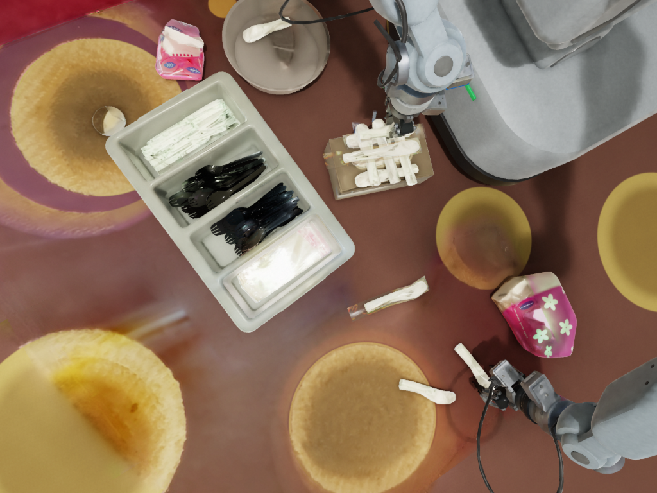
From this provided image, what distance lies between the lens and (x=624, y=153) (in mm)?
1067

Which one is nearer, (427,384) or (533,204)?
(427,384)

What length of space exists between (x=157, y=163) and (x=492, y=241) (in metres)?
0.852

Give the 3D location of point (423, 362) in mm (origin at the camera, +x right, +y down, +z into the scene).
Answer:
(237, 290, 927)

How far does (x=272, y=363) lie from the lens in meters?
0.873

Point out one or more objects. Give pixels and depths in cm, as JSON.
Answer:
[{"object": "white cutlery packet", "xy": [482, 378], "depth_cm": 92.5}, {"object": "black spork", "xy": [209, 170], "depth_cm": 84.3}]

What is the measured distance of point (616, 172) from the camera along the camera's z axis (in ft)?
3.469

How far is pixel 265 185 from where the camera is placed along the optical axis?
827 millimetres

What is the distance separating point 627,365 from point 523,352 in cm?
31.4

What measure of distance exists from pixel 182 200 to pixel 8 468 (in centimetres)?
66.5

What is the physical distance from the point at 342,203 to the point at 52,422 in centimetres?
80.3

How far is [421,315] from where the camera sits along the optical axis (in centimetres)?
93.7

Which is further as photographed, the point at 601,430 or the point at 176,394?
the point at 176,394

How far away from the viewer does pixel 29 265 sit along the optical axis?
81.4cm

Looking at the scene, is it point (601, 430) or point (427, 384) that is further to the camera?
point (427, 384)

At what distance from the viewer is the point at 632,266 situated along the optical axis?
1039mm

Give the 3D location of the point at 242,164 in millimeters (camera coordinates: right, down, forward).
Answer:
(-201, -192, 869)

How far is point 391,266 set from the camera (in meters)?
0.936
